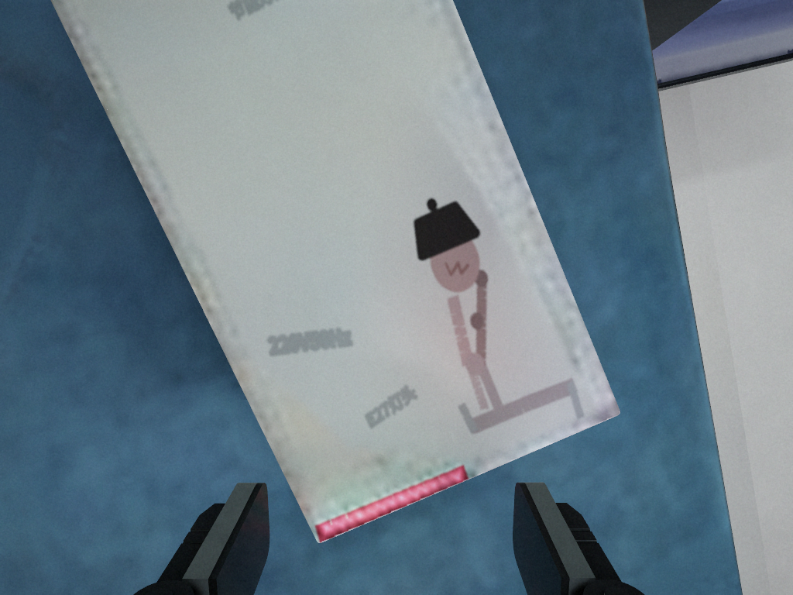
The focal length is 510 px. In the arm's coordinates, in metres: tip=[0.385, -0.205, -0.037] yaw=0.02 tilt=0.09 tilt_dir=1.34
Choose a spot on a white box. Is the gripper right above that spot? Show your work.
White box: at (419, 265)
Going straight down, the gripper lands at: (390, 477)
Error right in the image ≈ 0.009 m
Error up in the image ≈ 0.065 m
Image right, in the arm's axes = (cos(yaw), sin(yaw)) = (cos(0.02), sin(0.02)) = (1.000, 0.020)
Image up, in the arm's axes = (-sin(yaw), cos(yaw)) = (-0.020, 1.000)
Move = error right × image right + error up × image up = 0.009 × (1.000, 0.020) + 0.065 × (-0.020, 1.000) = (0.008, 0.065) m
Target = tip + move = (0.385, -0.205) + (0.008, 0.065) = (0.393, -0.140) m
Distance to move = √(0.008² + 0.065²) = 0.065 m
Lined up (within 0.02 m)? 0.065 ≥ 0.02, so no
